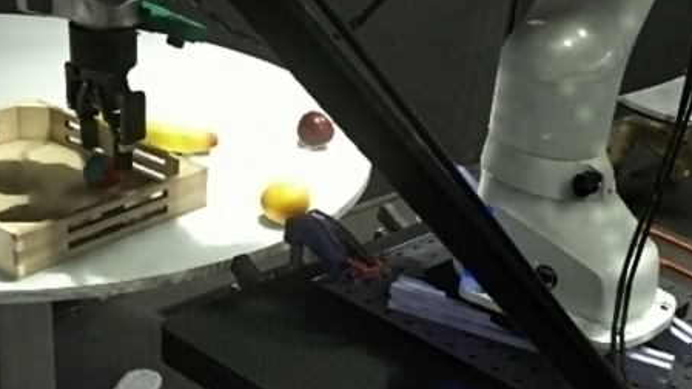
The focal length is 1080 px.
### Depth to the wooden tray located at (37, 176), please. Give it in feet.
That's 4.7 feet.

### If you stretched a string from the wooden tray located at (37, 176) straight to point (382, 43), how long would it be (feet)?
Close to 5.9 feet.

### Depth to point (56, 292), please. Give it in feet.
Roughly 3.9 feet.

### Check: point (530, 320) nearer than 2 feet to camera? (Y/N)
Y

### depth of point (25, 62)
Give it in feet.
About 6.0 feet.

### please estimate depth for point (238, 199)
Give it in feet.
Depth: 4.7 feet.

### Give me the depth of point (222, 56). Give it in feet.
About 6.5 feet from the camera.

